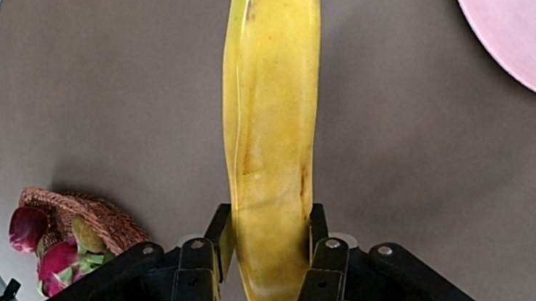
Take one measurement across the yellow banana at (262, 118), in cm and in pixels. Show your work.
Physical size ≈ 3.8 cm
Edges: (222, 117), (315, 121)
Size in the image = √((315 - 222)² + (121 - 117)²) = 93 px
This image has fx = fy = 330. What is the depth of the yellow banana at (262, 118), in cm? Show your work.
Depth = focal length × physical size / size in the image = 330 × 3.8 / 93 = 13.5 cm
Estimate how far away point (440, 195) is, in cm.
25.5
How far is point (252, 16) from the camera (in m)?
0.106
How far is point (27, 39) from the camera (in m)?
0.393
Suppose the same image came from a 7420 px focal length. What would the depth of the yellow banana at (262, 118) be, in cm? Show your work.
Depth = focal length × physical size / size in the image = 7420 × 3.8 / 93 = 303.2 cm
